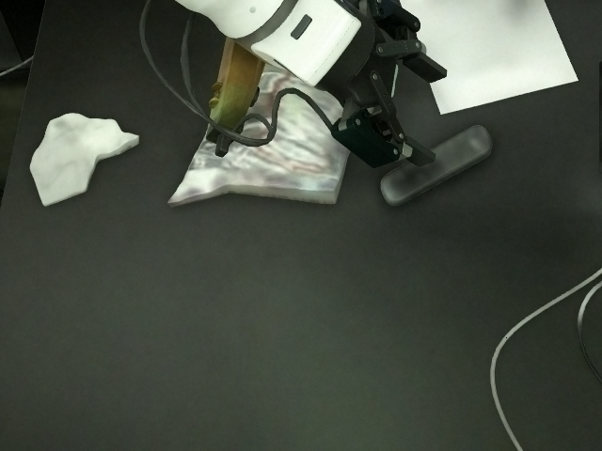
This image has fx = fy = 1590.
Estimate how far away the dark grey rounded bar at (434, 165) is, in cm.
151.2
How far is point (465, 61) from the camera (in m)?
1.530
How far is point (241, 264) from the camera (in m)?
1.442
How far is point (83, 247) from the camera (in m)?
1.457
